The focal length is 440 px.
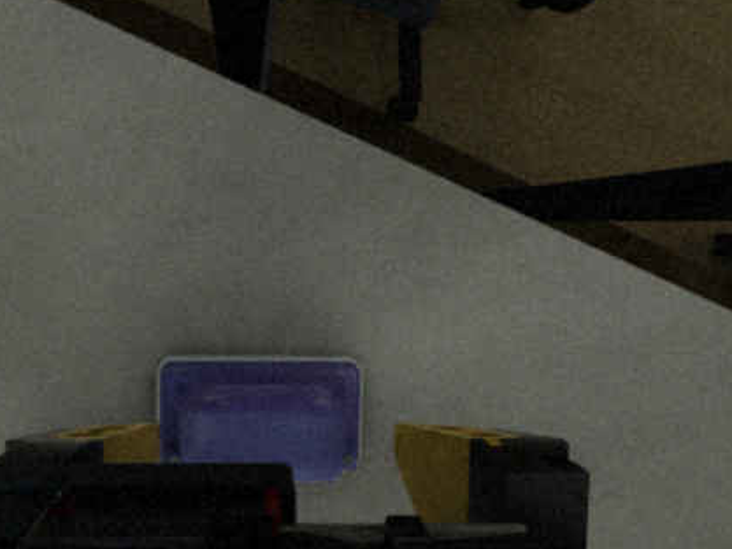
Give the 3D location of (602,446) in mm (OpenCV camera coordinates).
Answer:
(117, 90, 287)

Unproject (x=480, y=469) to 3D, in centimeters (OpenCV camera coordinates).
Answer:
(2.6, 5.0, 13.0)

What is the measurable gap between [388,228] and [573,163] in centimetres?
111.1

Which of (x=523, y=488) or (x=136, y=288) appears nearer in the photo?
(x=523, y=488)

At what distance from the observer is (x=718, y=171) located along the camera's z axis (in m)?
0.48

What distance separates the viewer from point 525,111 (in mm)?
1172

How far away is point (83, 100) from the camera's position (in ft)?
0.61

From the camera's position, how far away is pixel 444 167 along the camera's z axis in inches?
44.48

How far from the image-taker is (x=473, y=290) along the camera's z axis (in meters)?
0.26

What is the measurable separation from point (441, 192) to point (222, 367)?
144 mm

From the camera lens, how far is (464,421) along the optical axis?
26.3 centimetres

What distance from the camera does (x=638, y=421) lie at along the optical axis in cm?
29.1

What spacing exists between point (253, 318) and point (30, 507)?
14.3 cm

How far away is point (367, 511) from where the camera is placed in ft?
0.83

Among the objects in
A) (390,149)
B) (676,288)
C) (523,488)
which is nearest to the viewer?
(523,488)

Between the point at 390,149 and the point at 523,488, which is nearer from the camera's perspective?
the point at 523,488

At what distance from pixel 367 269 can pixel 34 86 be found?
0.19 meters

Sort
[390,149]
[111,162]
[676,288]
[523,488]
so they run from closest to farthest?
1. [523,488]
2. [111,162]
3. [676,288]
4. [390,149]

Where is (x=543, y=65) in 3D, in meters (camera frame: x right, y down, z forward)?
(0.393, -0.508, 1.171)

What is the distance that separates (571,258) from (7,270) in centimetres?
29.3

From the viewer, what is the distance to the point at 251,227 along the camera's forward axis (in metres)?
0.22

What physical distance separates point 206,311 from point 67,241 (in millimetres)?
79
